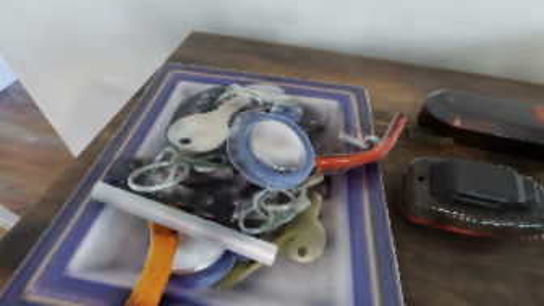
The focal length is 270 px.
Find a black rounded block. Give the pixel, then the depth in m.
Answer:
(460, 117), 0.178 m

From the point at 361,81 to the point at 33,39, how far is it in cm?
41.2

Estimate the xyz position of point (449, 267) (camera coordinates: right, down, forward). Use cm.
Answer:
(8.6, 5.7, 13.4)

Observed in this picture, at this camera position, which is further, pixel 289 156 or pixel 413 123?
pixel 413 123

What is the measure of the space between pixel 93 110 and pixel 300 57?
35.1 cm

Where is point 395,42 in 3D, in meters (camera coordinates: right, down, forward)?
(0.113, -0.100, 0.258)

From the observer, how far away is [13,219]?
67.8cm

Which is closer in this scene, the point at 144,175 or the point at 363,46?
the point at 144,175

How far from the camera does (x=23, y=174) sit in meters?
1.012

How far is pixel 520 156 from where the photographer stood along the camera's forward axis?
185 mm

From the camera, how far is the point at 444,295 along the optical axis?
0.411 feet

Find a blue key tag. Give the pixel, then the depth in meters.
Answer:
[279, 157], 0.108 meters

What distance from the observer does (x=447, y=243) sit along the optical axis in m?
0.143

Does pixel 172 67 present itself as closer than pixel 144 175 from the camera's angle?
No

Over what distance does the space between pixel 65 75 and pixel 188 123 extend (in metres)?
0.378

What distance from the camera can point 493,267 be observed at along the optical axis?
136mm

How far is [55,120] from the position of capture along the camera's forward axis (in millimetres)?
460

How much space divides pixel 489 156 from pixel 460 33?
11.7 centimetres

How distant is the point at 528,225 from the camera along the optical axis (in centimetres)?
12.7
